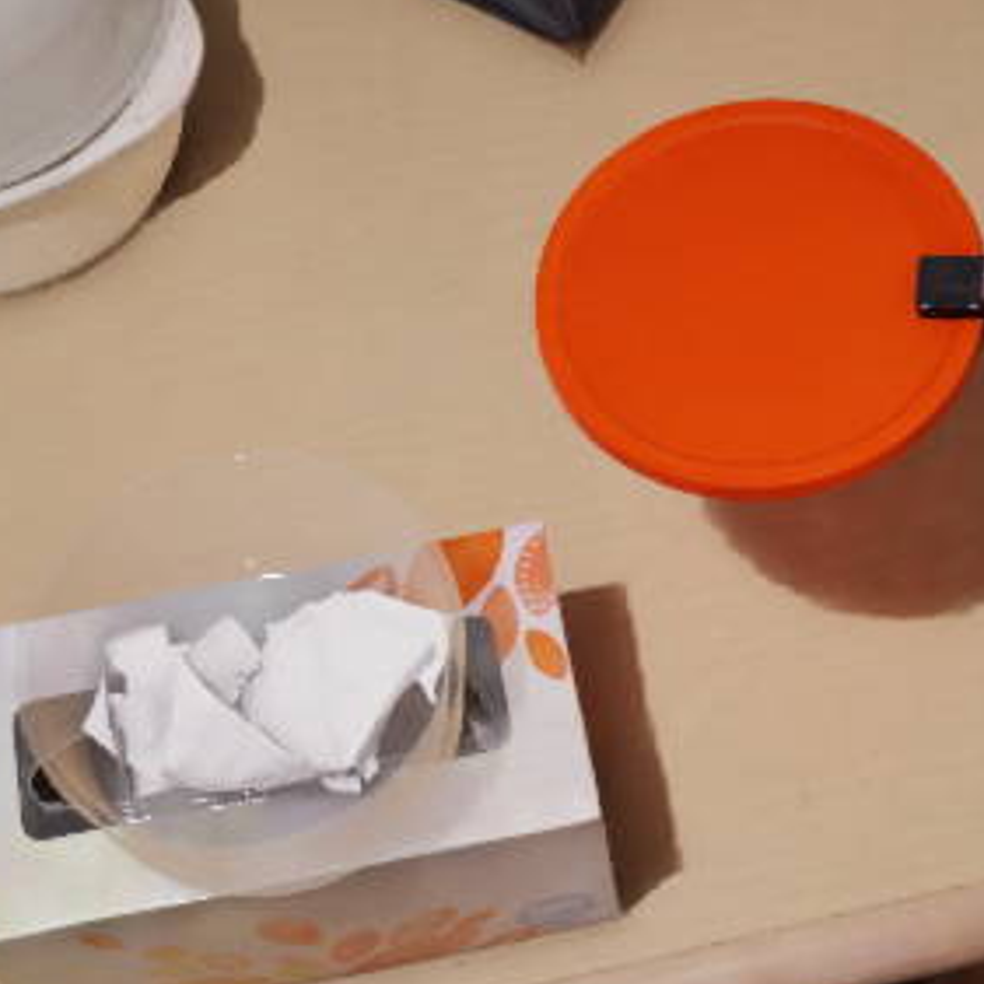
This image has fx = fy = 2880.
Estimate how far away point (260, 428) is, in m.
1.221
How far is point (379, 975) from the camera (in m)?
1.118
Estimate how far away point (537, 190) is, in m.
1.274
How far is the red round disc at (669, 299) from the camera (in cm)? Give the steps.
Physical size ≈ 13.1 cm
Endpoints: (535, 299), (913, 299)
Apparent size = 913 - 535 = 378 px
Distance from the camera = focal length * physical size / apparent size = 2880 * 13.1 / 378 = 99.8 cm
